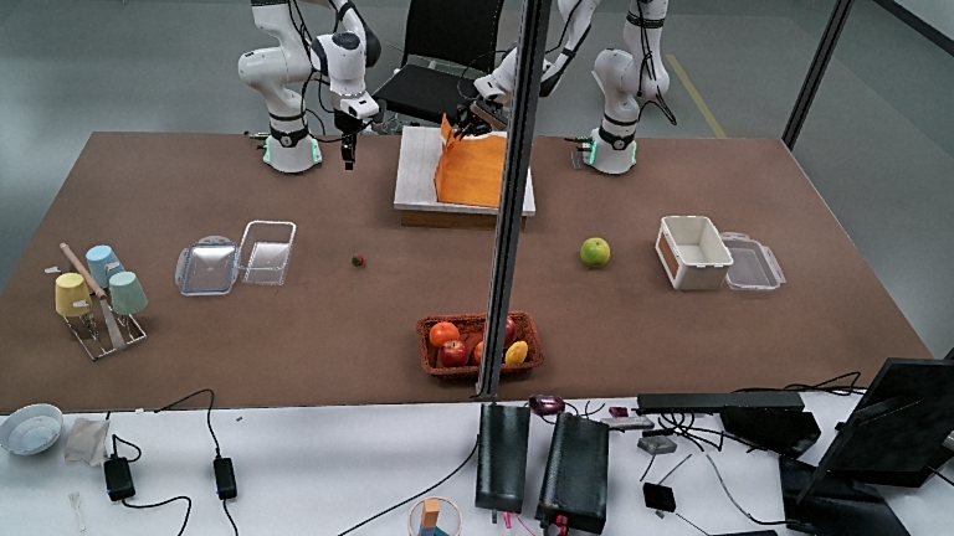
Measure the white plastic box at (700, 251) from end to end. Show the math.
Real size ≈ 20.2 cm
Edges: (658, 253), (728, 251)
Size in pixels = √((728 - 658)² + (253 - 251)²) = 70 px
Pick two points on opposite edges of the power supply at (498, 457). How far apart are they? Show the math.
Real size ≈ 10.5 cm
Edges: (477, 456), (526, 460)
Size in pixels = √((526 - 477)² + (460 - 456)²) = 49 px
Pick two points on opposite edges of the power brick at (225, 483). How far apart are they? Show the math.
Real size ≈ 8.6 cm
Edges: (222, 457), (227, 498)
Size in pixels = √((227 - 222)² + (498 - 457)²) = 41 px
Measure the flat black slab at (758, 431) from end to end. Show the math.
Real size ≈ 21.1 cm
Edges: (724, 429), (819, 437)
Size in pixels = √((819 - 724)² + (437 - 429)²) = 95 px
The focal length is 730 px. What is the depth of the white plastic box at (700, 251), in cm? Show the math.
Distance from the camera = focal length × real size / size in pixels = 730 × 20.2 / 70 = 210.7 cm
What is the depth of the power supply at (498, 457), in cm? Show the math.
Distance from the camera = focal length × real size / size in pixels = 730 × 10.5 / 49 = 156.4 cm
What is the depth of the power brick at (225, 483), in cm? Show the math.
Distance from the camera = focal length × real size / size in pixels = 730 × 8.6 / 41 = 153.1 cm
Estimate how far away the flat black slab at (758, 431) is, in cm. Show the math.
Distance from the camera = focal length × real size / size in pixels = 730 × 21.1 / 95 = 162.1 cm
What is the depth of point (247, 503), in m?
1.480
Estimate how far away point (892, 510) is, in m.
1.568
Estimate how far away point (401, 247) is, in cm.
213.1
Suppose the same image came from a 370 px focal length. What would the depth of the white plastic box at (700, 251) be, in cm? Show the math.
Distance from the camera = focal length × real size / size in pixels = 370 × 20.2 / 70 = 106.8 cm
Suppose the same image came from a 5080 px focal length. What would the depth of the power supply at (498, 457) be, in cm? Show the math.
Distance from the camera = focal length × real size / size in pixels = 5080 × 10.5 / 49 = 1088.6 cm
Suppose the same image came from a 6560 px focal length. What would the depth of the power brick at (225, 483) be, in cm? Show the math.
Distance from the camera = focal length × real size / size in pixels = 6560 × 8.6 / 41 = 1376.0 cm
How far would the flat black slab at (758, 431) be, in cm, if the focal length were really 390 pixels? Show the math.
Distance from the camera = focal length × real size / size in pixels = 390 × 21.1 / 95 = 86.6 cm
